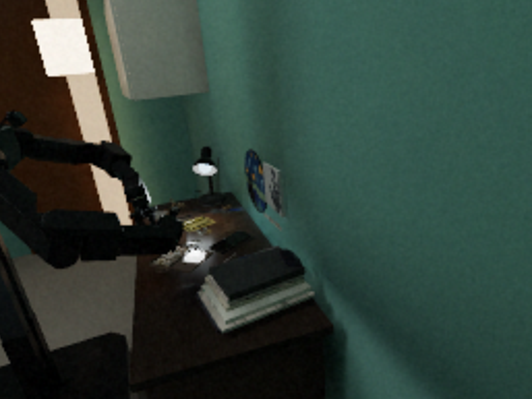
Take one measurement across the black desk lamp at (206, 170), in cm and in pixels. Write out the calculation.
Actual size ≈ 28.0 cm
Endpoints: (202, 149), (213, 204)
Size in pixels = sqrt((213 - 202)^2 + (204 - 149)^2) = 56 px
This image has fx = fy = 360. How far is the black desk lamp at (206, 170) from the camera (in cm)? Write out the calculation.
Distance from the camera = focal length * actual size / size in pixels = 360 * 28.0 / 56 = 180.0 cm
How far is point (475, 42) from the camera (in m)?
0.428
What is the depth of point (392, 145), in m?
0.611
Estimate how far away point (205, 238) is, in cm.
144.1
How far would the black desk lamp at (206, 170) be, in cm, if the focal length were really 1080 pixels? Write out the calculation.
Distance from the camera = focal length * actual size / size in pixels = 1080 * 28.0 / 56 = 540.0 cm
